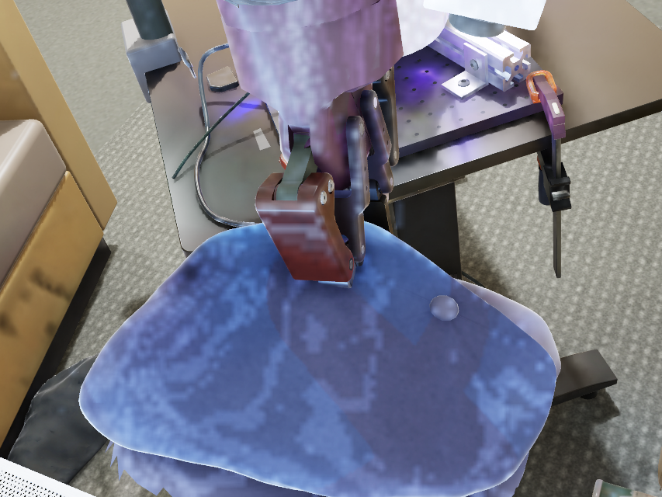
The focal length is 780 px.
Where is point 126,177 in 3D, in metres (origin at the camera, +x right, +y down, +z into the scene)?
(-0.560, -0.194, 2.108)

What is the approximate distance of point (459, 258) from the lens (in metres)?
1.047

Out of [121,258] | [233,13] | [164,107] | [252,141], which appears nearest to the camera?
[233,13]

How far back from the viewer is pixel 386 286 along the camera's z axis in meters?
0.367

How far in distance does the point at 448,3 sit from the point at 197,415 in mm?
189

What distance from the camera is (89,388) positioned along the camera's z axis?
33.3cm

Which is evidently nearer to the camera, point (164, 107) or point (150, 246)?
point (164, 107)

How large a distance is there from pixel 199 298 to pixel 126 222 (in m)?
1.702

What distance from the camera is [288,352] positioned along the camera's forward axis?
1.144 ft

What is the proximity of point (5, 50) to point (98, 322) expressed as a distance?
2.087 ft

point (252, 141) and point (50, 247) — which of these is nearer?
point (252, 141)

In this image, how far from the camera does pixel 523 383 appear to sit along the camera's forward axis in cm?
34.8

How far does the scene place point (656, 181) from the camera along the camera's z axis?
1.765 m

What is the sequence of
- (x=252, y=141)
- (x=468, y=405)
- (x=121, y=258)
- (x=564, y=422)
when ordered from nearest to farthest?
(x=468, y=405) < (x=252, y=141) < (x=564, y=422) < (x=121, y=258)

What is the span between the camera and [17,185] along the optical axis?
1467 millimetres

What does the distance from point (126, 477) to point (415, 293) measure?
1.269m

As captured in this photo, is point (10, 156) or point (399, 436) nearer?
point (399, 436)

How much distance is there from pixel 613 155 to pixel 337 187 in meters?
1.639

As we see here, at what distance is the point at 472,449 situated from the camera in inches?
12.81

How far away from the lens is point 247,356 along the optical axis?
344 millimetres

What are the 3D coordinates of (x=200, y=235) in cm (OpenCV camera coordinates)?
(-13.7, -1.3, 81.2)

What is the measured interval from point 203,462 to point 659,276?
145.8 cm

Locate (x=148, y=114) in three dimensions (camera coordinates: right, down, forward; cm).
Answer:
(-54.2, -39.8, 229.2)
